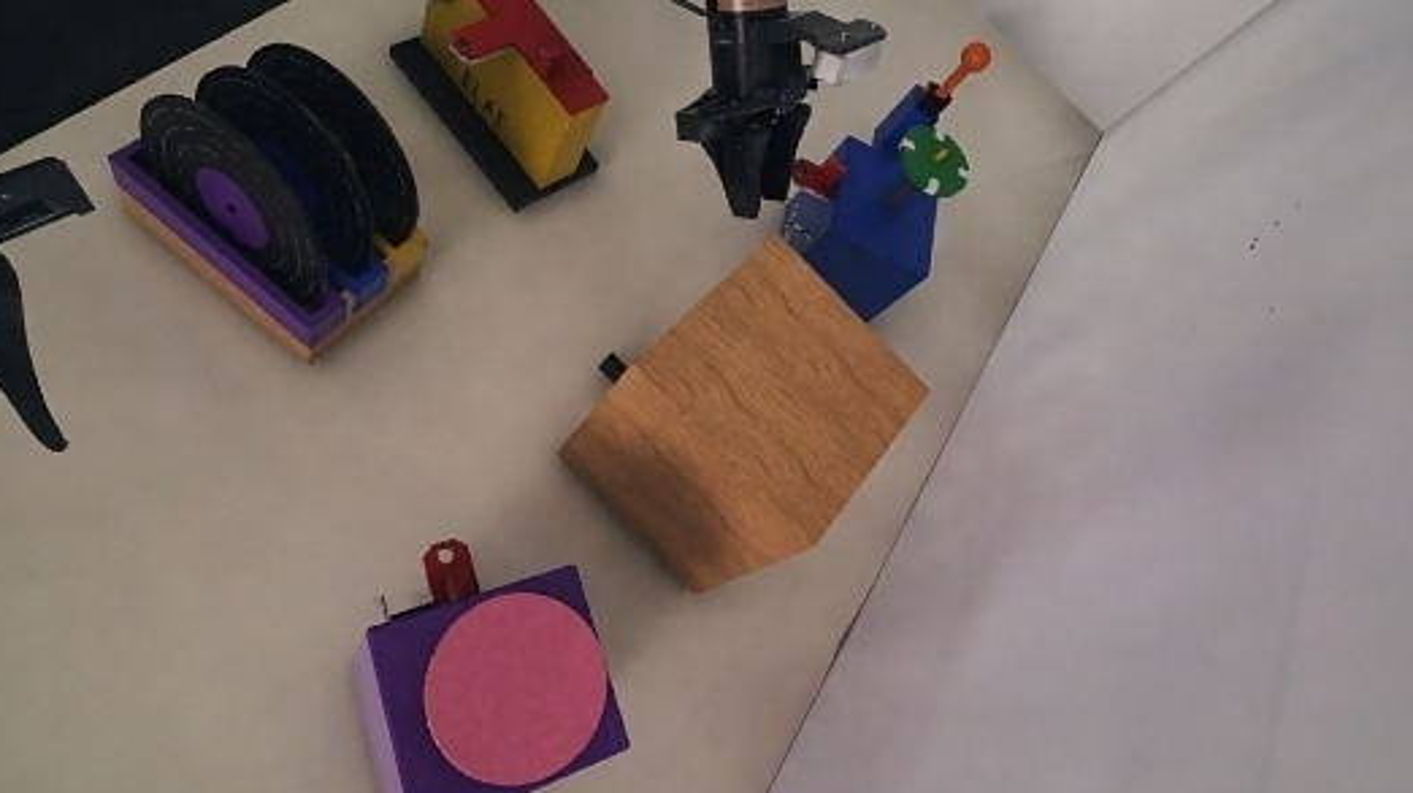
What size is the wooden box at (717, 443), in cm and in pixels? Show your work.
Real size ≈ 23.4 cm
Endpoints: (630, 529), (854, 311)
Size in pixels = √((854 - 630)² + (529 - 311)²) = 313 px
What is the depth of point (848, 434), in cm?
55.2
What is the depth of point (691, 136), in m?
0.572
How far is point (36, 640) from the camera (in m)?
0.494
